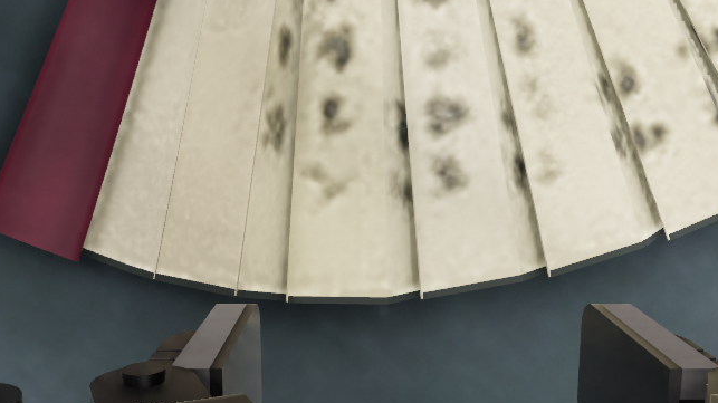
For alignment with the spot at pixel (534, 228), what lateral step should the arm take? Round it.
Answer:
Right: 5 cm
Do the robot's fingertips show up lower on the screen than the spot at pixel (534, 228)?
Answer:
Yes
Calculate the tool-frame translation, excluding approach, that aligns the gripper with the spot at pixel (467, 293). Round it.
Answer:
Right: 3 cm, down: 2 cm
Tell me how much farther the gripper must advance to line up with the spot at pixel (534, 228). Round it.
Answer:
Approx. 13 cm
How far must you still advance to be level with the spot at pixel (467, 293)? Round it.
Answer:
Approx. 14 cm
